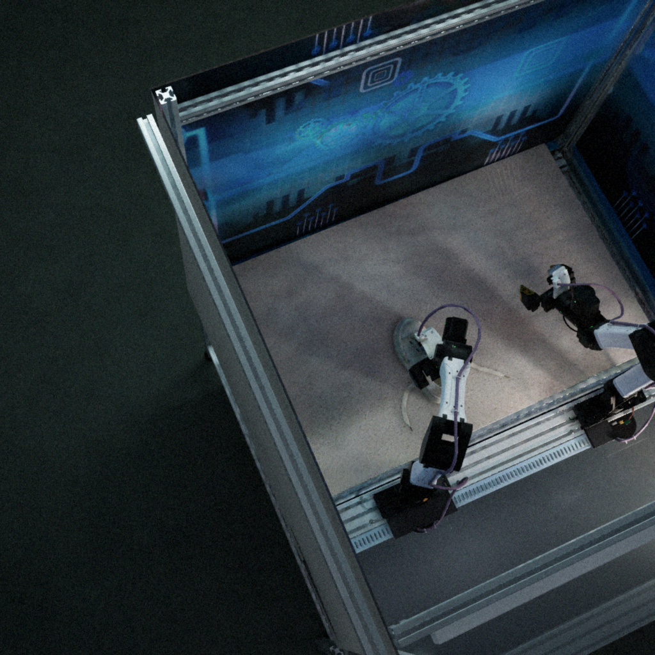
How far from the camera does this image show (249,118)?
72.03 inches

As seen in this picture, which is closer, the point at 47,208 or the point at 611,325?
the point at 611,325

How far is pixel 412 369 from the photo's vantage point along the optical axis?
2249 millimetres

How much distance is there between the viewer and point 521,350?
2.479 m

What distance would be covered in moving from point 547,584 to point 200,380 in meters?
1.987

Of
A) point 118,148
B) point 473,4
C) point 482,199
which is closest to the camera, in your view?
point 473,4

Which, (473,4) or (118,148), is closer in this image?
(473,4)

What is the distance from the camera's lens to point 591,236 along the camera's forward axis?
8.545 feet

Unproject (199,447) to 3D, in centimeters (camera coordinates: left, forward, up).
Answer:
(44.8, 309.0, -42.1)

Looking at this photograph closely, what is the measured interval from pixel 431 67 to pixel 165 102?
0.665 metres

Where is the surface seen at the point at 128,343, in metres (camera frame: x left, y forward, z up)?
(0.721, 3.187, -0.059)

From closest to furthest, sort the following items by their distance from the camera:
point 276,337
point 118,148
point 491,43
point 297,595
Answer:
point 491,43, point 276,337, point 297,595, point 118,148

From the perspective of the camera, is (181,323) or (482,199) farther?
(181,323)

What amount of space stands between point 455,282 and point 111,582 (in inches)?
59.67

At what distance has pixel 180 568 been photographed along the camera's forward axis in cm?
296.0

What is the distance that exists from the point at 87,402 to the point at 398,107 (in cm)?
165.1

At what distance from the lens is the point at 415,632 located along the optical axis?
4.204 ft

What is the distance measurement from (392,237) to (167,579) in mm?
1377

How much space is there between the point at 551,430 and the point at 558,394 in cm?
11.2

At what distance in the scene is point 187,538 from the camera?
2.992m

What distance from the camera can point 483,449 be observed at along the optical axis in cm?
238.3

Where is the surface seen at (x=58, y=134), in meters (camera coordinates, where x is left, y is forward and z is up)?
(1.046, 3.426, 0.752)

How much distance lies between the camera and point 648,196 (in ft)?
8.061
